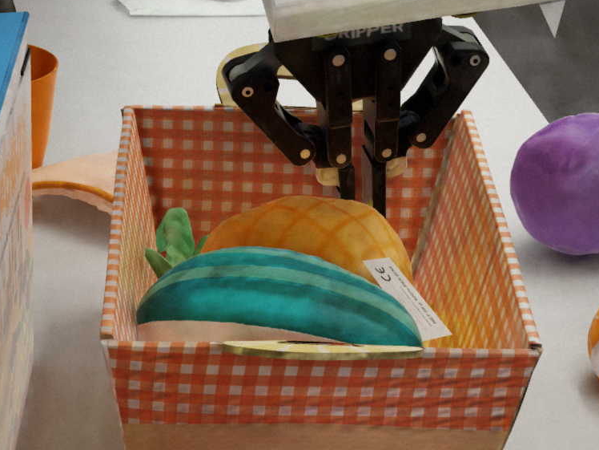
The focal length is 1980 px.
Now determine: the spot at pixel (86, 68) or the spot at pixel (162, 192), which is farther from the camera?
spot at pixel (86, 68)
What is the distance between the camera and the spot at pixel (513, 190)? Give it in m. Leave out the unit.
1.105
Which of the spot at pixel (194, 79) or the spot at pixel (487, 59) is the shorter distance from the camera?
spot at pixel (487, 59)
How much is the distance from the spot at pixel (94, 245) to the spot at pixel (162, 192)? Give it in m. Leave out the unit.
0.089
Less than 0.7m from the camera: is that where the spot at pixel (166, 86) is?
No
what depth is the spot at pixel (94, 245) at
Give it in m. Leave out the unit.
1.107
